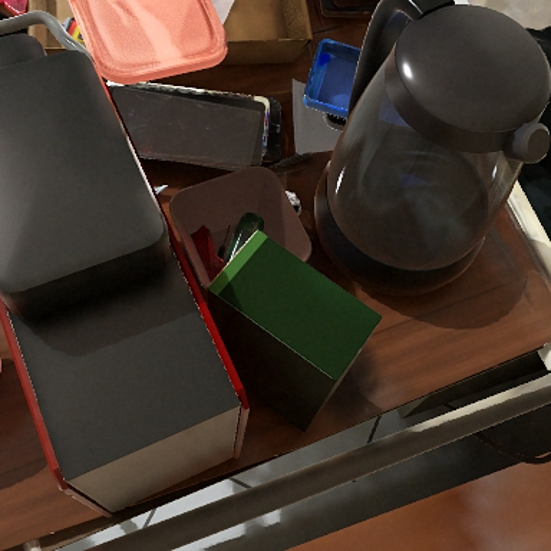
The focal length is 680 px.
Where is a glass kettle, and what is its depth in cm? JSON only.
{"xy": [403, 213], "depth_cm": 50.1}
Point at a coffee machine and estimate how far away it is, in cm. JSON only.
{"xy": [98, 227], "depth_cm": 37.1}
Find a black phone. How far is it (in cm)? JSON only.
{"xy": [256, 158], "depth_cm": 62.2}
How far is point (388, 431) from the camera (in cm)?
131.0
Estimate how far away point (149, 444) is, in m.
0.361
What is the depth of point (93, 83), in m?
0.410
